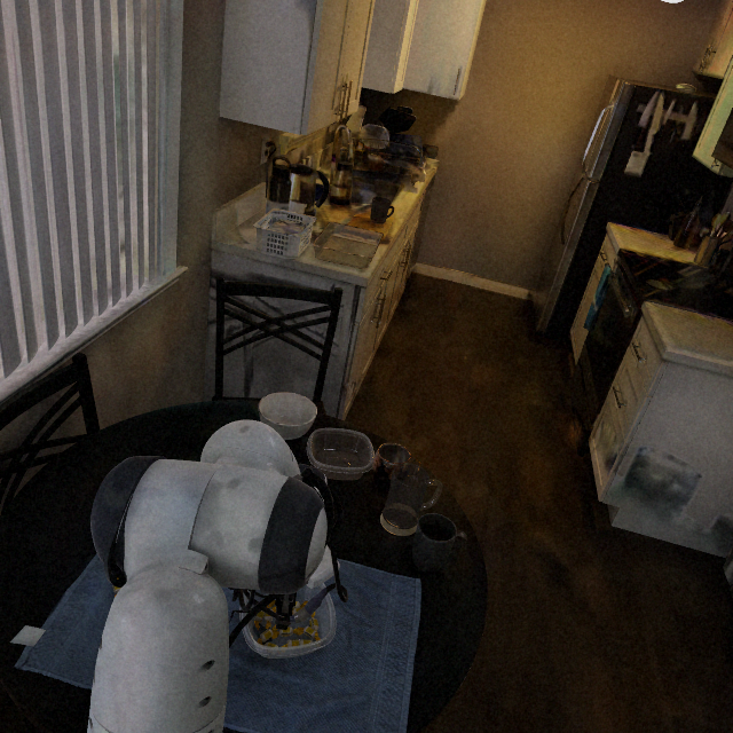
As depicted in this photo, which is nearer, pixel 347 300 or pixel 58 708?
pixel 58 708

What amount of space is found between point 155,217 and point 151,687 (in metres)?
1.81

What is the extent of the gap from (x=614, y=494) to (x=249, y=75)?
7.314 ft

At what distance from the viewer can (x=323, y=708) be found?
109.2 cm

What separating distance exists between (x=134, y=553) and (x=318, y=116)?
2.13 m

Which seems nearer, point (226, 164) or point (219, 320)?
point (219, 320)

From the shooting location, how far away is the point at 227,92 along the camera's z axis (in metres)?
2.26

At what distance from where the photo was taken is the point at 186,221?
2260 mm

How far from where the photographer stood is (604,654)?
221.6 centimetres

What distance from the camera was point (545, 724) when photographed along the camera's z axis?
1952 millimetres

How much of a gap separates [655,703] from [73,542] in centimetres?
188.9

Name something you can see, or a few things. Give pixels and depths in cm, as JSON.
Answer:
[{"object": "gray mug", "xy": [430, 548], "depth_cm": 136.1}, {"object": "empty clear plastic container", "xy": [356, 447], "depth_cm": 173.2}, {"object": "chair", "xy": [310, 296], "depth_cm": 234.8}, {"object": "white basket", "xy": [289, 234], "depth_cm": 242.6}, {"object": "clear glass", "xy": [416, 478], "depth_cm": 150.7}]

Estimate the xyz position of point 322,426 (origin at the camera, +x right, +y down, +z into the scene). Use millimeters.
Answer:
(-127, 173, 1823)

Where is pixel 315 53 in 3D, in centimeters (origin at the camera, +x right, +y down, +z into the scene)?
(-17.3, -106.2, 214.7)

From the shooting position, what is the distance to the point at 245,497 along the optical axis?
561 mm

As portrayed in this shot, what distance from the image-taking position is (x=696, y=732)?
2019 mm

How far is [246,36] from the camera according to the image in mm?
2162

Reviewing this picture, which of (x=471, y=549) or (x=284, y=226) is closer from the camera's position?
(x=471, y=549)
